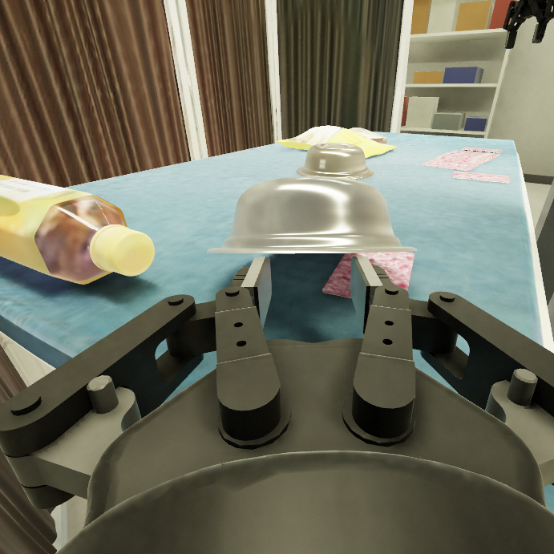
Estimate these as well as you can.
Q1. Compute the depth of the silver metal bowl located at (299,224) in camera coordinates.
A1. 6.3 inches

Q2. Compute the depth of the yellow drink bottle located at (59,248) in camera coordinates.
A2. 8.6 inches

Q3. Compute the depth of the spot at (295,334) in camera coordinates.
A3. 7.3 inches

